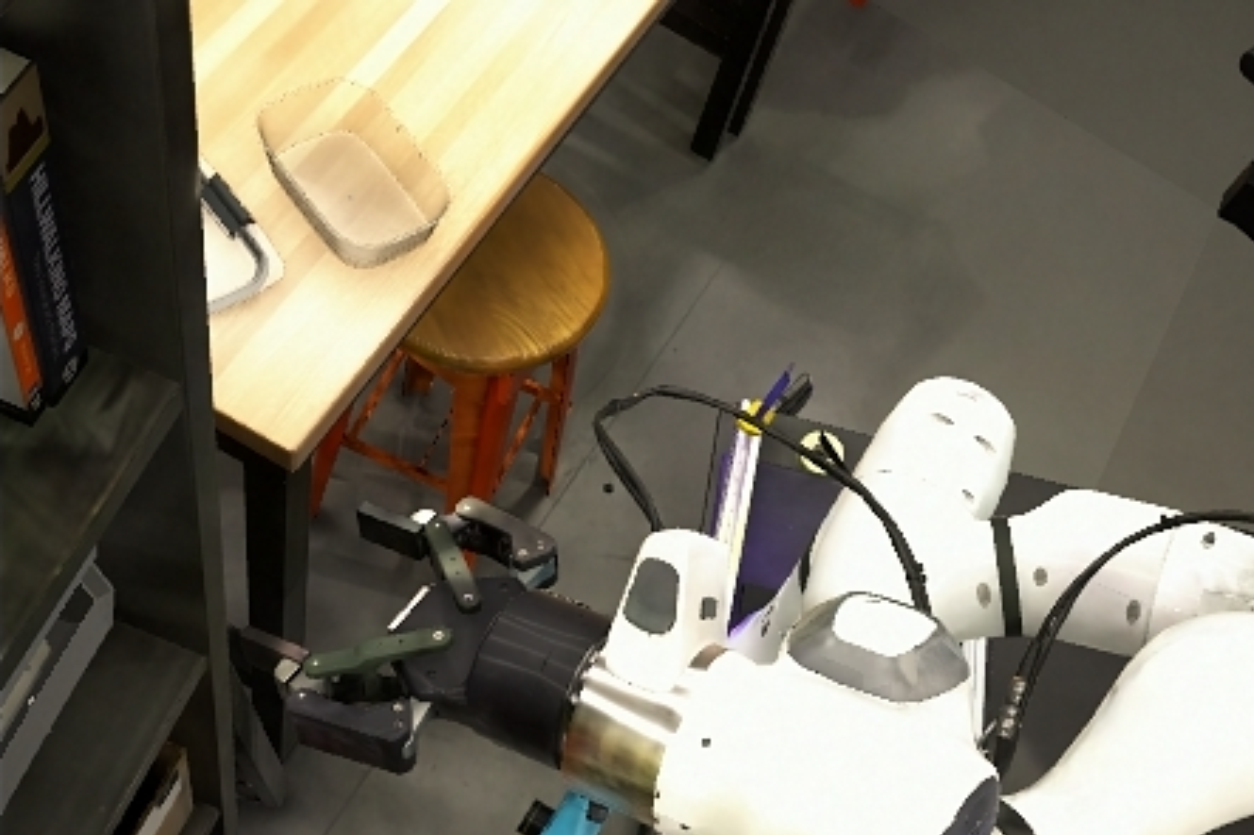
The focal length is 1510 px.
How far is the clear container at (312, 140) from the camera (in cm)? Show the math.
Actual span ≈ 19.4 cm
Edge pixels: (289, 91), (415, 248)
Span in the image = √((415 − 289)² + (248 − 91)²) = 201 px
Depth = focal length × actual span ÷ span in the image = 1510 × 19.4 ÷ 201 = 145.7 cm
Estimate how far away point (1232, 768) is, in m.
0.78
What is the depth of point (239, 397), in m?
1.36
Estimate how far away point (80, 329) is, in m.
0.76
